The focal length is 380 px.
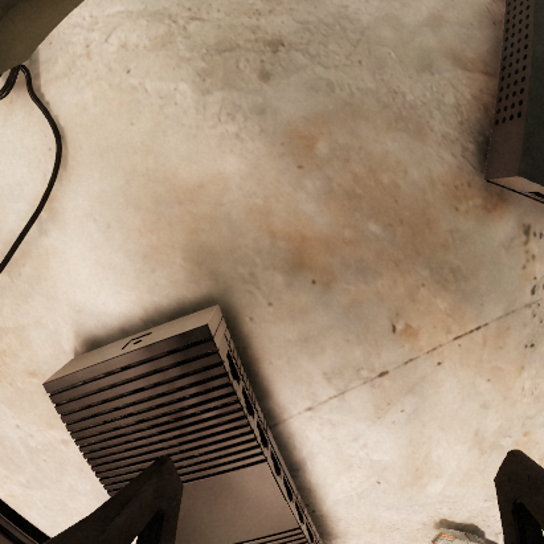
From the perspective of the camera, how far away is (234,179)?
0.133 meters

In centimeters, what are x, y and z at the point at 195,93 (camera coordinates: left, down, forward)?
(2.9, -6.5, 12.8)

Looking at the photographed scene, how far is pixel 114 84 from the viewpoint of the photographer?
0.127 metres

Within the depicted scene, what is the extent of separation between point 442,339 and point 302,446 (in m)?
0.074

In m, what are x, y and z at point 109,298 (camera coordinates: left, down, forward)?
(0.063, 0.009, 0.139)

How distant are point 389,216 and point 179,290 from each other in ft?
0.266

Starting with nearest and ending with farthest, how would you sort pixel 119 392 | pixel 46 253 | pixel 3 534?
pixel 119 392
pixel 46 253
pixel 3 534

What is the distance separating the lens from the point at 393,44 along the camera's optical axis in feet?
0.409

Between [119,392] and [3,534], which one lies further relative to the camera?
[3,534]

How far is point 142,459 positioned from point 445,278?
5.20 inches

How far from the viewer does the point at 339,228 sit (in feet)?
0.444

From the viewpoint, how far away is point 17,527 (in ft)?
0.514

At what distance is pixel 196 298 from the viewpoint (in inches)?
5.46

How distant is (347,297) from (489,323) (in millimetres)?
63

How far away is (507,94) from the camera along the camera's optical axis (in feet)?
0.378

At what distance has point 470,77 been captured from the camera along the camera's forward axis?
0.126 metres
